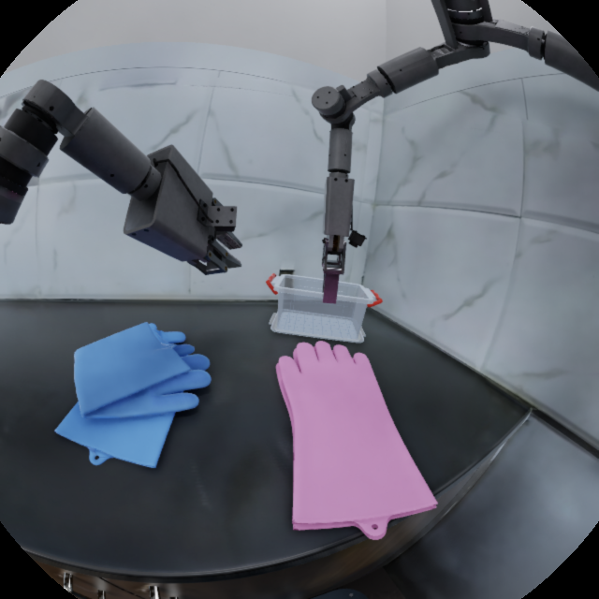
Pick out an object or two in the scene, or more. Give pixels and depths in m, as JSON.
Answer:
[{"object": "clear plastic box", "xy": [292, 314], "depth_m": 0.493}, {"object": "pink silicone glove", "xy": [303, 526], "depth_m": 0.144}, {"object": "folded blue silicone glove", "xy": [149, 372], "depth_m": 0.259}]

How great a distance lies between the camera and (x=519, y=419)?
265mm

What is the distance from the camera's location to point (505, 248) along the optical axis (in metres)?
0.352

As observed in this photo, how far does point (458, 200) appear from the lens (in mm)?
443

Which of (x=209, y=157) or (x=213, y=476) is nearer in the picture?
(x=213, y=476)

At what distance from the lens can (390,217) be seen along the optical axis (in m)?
0.646

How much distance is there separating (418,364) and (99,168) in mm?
530

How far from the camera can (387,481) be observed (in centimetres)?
18.6

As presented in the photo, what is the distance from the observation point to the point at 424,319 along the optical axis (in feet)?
1.793

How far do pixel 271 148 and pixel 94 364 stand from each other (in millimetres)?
588

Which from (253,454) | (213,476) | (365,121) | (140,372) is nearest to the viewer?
(213,476)

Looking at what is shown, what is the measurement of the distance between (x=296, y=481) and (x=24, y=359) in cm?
44.3

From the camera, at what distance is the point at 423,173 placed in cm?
52.3

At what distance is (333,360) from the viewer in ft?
1.291

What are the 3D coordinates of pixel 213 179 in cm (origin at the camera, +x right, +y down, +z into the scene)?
(-20.3, -28.5, 54.0)

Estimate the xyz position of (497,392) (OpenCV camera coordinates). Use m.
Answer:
(0.353, 0.166, 0.342)

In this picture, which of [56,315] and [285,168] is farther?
[285,168]

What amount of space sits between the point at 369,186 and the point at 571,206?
55.0 centimetres
